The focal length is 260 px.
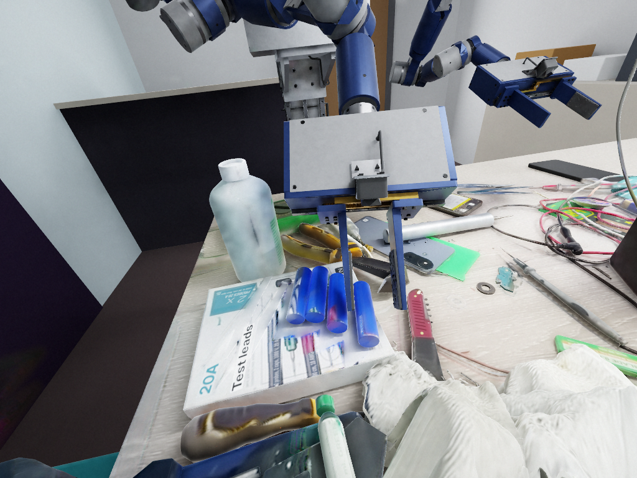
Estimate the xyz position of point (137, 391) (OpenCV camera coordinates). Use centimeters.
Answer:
(-70.3, 59.4, 100.0)

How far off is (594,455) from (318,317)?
0.592ft

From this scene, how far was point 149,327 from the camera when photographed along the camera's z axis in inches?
49.85

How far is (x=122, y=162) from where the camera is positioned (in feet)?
5.09

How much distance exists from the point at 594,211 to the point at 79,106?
2.08m

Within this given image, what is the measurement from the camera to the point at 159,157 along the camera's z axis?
1.57 metres

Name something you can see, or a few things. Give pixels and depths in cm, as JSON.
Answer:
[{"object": "grey test probe", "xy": [596, 322], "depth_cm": 24.0}, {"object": "red handled knife", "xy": [422, 322], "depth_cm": 25.1}, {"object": "white bottle", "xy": [247, 231], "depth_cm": 28.9}, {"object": "silver electric screwdriver", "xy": [448, 223], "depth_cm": 38.1}]

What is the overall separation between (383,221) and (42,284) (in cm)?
148.4

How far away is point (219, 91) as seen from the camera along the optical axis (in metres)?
1.44

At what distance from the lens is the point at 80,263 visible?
4.389 ft

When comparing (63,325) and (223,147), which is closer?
(63,325)

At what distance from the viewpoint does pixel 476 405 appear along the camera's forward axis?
16.3 centimetres

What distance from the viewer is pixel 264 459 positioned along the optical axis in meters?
0.16

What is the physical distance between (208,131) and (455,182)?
5.379 ft

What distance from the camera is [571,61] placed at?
1.34 metres

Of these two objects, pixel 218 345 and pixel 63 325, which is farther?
pixel 63 325

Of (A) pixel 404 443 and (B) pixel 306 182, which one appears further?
(B) pixel 306 182

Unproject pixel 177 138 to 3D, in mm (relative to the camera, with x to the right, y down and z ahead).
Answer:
(-840, -599, 1532)
